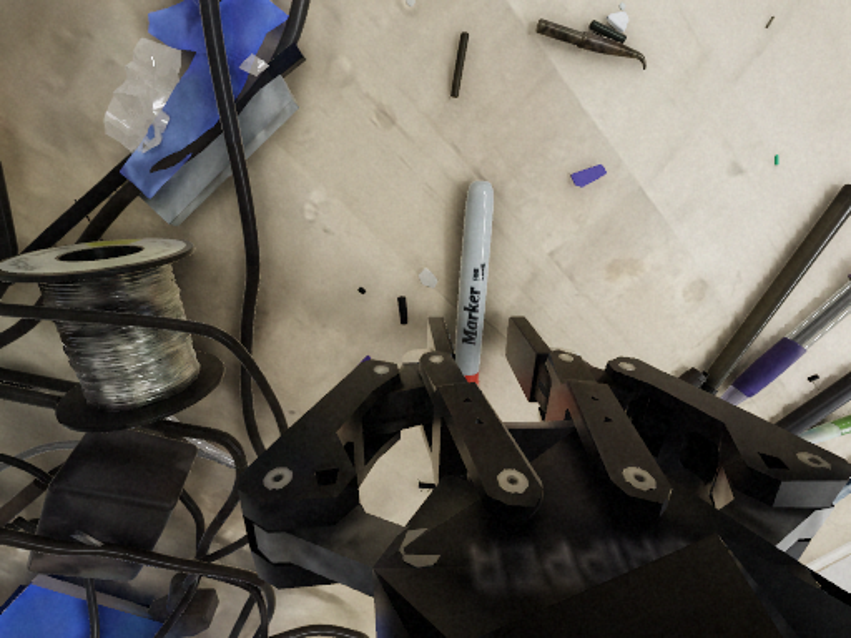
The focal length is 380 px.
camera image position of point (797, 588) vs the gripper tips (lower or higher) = lower
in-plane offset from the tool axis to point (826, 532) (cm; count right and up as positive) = (25.8, -16.4)
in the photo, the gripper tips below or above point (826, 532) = above
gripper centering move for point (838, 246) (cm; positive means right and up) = (17.3, 3.7)
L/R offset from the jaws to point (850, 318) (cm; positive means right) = 19.7
